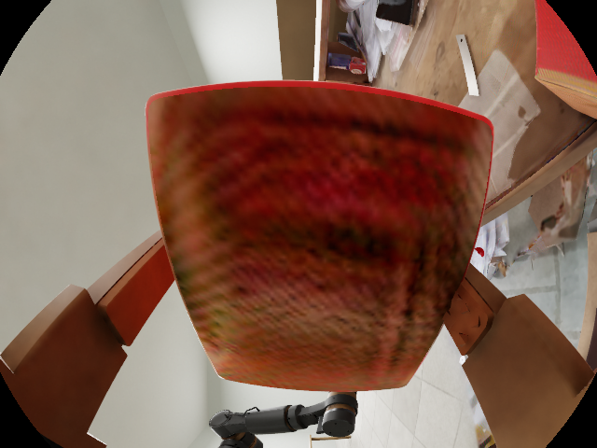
Determine whether point (538, 134) is located at a distance greater than 6 cm from the camera. Reply YES or NO.
=> YES
how far the small cutter blade at (465, 57) from the red taped box at (243, 175)
[centimetres] Leave out the unit.
=> 31.3
What's the camera depth reading for the small cutter blade at (465, 57) (centimetres)? Leave out the unit.
=> 17.0
point (361, 30) further from lens than the red taped box at (243, 175)
Reply YES or NO.
=> YES
Which is the more distant of point (410, 257) and point (536, 290)?
=> point (536, 290)
Pick the nearer of point (395, 63) and point (339, 306).
=> point (339, 306)
i need the depth for point (518, 223)
[centimetres] Leave out the unit.
=> 69.2
From point (395, 63), how far is point (361, 30) (centimetres)? Leave out the unit.
=> 27.7
